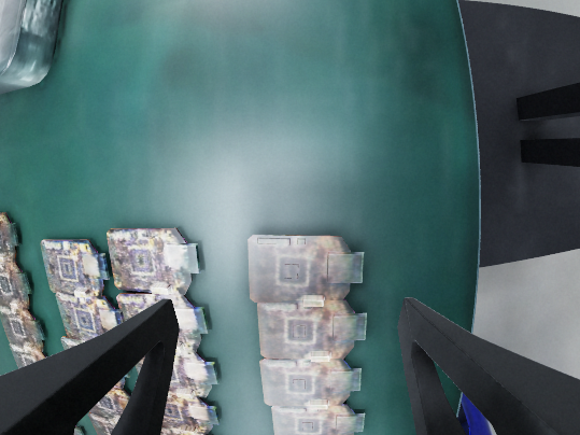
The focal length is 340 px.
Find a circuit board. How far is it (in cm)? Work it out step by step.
Pixel: (271, 265)
Edges: (248, 270), (362, 270)
Apparent size = 362 - 248 = 114 px
Actual size ~ 6.2 cm
Depth = focal length * actual size / apparent size = 340 * 6.2 / 114 = 18.5 cm
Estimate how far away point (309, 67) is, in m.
0.169
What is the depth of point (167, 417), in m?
0.203
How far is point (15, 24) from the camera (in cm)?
13.9
